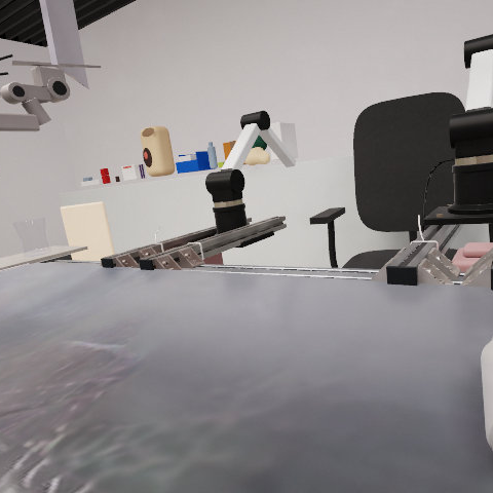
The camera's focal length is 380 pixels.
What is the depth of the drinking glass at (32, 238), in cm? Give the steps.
Real size ≈ 8.5 cm
Opposite edges: (29, 219), (35, 255)
Apparent size = √((35 - 29)² + (255 - 219)²) = 36 px
Depth = focal length × real size / apparent size = 380 × 8.5 / 36 = 89.7 cm
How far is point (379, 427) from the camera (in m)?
0.191
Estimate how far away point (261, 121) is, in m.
0.918
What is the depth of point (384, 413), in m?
0.201
